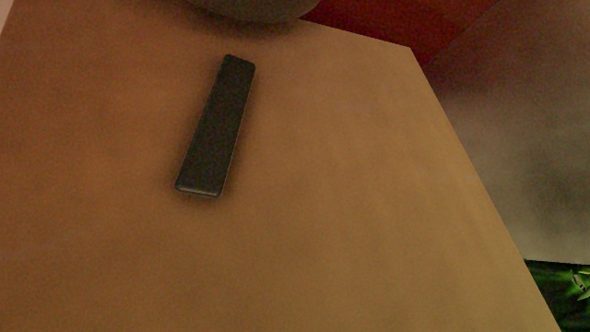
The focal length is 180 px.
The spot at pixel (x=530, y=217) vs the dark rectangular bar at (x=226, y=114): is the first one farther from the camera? yep
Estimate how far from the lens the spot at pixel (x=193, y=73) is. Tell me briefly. Maybe 11.1 centimetres.
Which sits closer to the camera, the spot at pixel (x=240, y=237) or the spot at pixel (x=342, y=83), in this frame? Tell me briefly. It looks like the spot at pixel (x=240, y=237) is nearer.
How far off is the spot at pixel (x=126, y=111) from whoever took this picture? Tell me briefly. It's roughly 9.0 centimetres from the lens.
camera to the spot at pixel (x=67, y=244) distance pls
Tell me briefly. Around 6.7 centimetres.
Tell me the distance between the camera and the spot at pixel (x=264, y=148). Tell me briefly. Around 10.9 centimetres.
